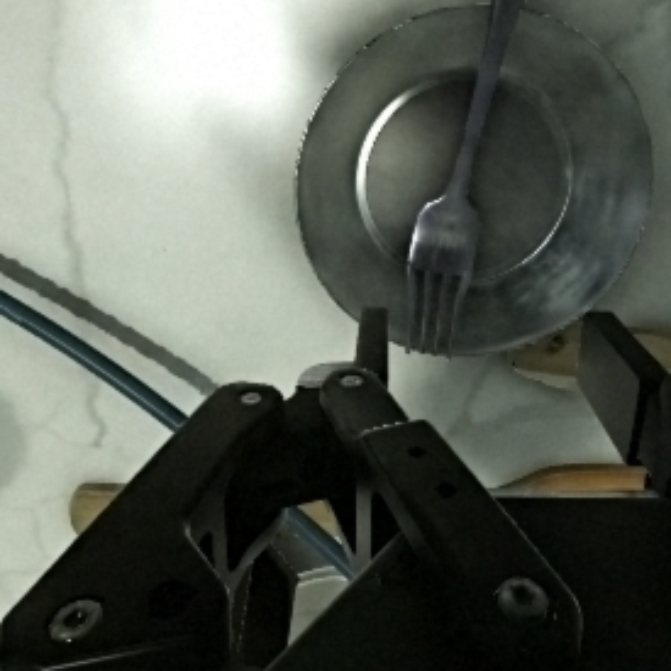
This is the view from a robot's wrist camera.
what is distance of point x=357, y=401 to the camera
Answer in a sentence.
The depth of point x=357, y=401 is 11.3 cm.
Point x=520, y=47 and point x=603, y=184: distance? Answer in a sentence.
The straight-line distance between point x=520, y=47 and point x=603, y=184 is 6.4 cm.
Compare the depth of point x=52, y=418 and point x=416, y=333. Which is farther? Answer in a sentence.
Of point x=52, y=418 and point x=416, y=333, the more distant from the viewpoint is point x=52, y=418.
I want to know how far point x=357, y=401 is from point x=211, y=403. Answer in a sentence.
The 3D distance between point x=357, y=401 and point x=211, y=403 comes to 2.6 cm.
